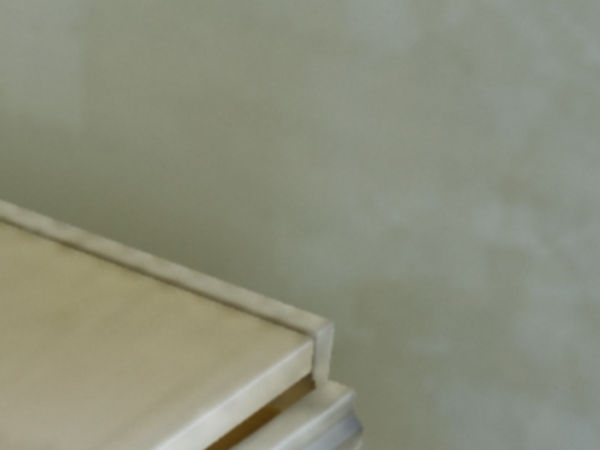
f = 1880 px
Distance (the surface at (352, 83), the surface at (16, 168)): 26.5 cm.
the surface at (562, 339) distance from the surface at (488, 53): 16.3 cm.
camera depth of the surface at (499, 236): 103.5 cm.
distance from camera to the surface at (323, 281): 110.7 cm.
